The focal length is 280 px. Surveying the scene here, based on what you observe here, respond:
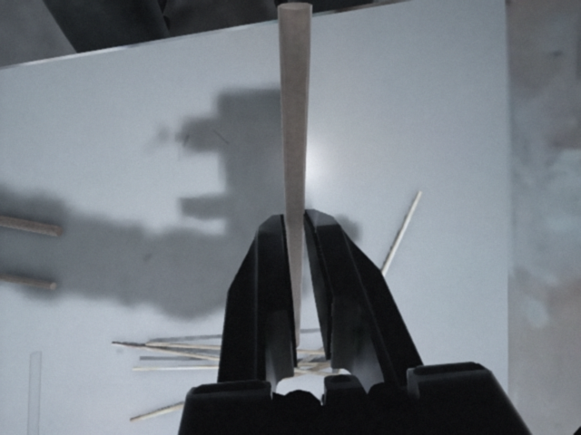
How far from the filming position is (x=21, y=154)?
192 mm

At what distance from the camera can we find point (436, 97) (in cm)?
19.5

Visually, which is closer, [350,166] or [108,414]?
[350,166]

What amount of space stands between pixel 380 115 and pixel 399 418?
0.648 feet

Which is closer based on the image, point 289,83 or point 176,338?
point 289,83

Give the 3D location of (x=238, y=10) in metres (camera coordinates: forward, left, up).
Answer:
(0.855, 0.158, 0.627)

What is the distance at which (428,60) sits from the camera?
0.190 meters

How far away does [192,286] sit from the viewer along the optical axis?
0.697 ft

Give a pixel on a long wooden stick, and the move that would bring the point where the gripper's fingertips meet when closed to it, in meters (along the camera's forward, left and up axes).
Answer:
(172,409), offset (0.114, 0.095, -0.152)

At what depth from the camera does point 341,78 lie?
191mm

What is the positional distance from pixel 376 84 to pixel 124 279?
22.8cm

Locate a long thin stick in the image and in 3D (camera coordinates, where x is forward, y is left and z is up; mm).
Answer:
(293, 128), at (76, -1, 24)

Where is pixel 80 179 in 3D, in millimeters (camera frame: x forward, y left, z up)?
(196, 146, 26)

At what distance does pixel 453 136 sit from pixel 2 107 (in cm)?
30.6

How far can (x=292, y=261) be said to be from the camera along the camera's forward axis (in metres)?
0.125

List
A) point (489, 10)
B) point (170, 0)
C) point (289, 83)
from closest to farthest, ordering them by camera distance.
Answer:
point (289, 83), point (489, 10), point (170, 0)

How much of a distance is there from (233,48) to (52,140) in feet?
0.451

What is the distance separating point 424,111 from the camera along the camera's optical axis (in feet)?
0.643

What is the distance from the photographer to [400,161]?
0.202 meters
